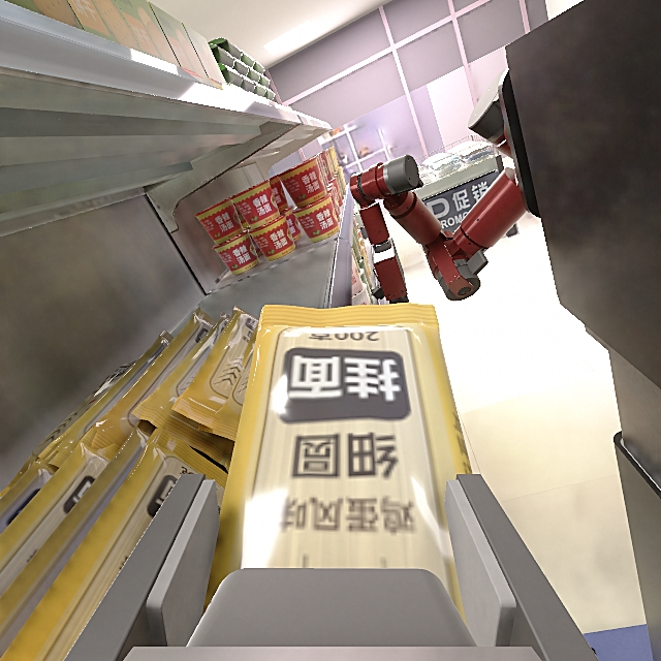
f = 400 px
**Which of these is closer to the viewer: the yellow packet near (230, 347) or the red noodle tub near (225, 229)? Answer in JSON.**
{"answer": "yellow packet"}

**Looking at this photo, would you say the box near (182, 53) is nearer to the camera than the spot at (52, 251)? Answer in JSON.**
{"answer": true}

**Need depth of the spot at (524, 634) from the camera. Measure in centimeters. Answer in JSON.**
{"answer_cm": 7.1}

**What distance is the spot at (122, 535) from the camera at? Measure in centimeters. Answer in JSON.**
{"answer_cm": 21.4}

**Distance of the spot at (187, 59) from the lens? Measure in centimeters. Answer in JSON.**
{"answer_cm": 38.4}

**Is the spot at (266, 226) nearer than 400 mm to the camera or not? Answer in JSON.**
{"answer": false}

